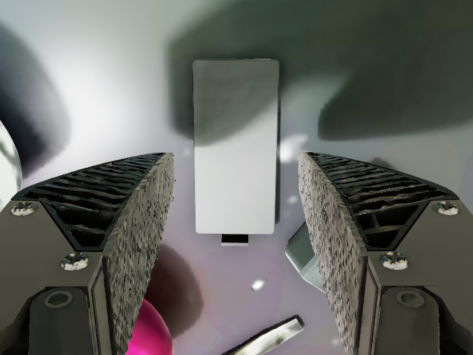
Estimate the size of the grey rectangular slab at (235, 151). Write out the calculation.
Actual size ≈ 6.7 cm
Endpoints: (235, 59), (235, 245)
Size in the image = 245 - 59 = 186 px
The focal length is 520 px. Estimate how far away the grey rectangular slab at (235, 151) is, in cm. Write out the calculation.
Distance = focal length · actual size / size in the image = 520 · 6.7 / 186 = 18.7 cm
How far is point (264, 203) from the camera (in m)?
0.181
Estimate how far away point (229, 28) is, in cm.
16.5
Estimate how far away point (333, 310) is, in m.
0.114
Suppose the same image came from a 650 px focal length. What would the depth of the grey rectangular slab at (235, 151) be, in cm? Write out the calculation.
Distance = focal length · actual size / size in the image = 650 · 6.7 / 186 = 23.4 cm
